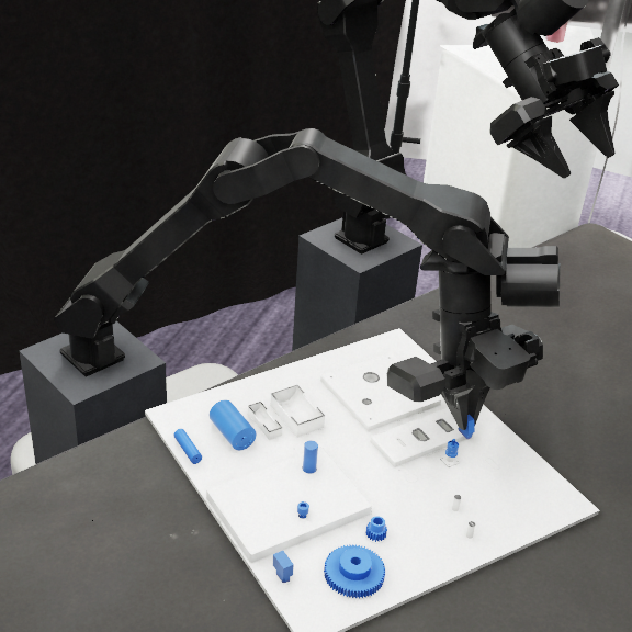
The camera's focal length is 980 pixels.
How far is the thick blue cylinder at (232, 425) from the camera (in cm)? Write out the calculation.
Real size ≈ 6.4 cm
Endpoints: (215, 405), (250, 445)
Size in pixels = √((250 − 215)² + (445 − 405)²) = 53 px
Depth = focal length × real size / size in pixels = 980 × 6.4 / 53 = 118.3 cm
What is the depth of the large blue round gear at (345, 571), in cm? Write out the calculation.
Real size ≈ 6.2 cm
Endpoints: (323, 571), (385, 571)
Size in pixels = 385 − 323 = 62 px
Depth = focal length × real size / size in pixels = 980 × 6.2 / 62 = 98.0 cm
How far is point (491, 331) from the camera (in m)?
1.09
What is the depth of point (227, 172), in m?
1.05
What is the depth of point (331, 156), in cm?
102.9
